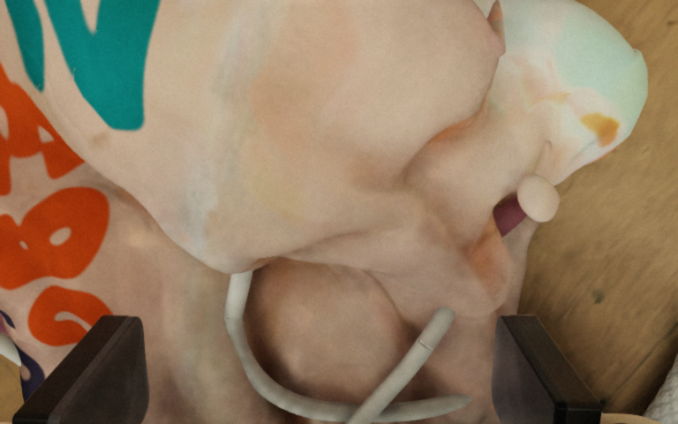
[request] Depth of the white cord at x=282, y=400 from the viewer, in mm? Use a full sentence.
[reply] The range from the camera to the white cord at x=282, y=400 is 179 millimeters.
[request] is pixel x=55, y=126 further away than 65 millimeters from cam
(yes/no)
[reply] Yes
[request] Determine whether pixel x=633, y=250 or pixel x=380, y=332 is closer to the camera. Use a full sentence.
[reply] Of pixel x=380, y=332 and pixel x=633, y=250, the one nearer the lens is pixel x=380, y=332.
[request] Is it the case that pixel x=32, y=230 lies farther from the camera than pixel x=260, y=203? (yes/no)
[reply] Yes
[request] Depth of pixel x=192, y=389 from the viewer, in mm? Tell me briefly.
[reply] The picture puts pixel x=192, y=389 at a depth of 174 millimeters.
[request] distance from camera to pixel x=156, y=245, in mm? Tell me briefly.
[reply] The range from the camera to pixel x=156, y=245 is 166 millimeters.
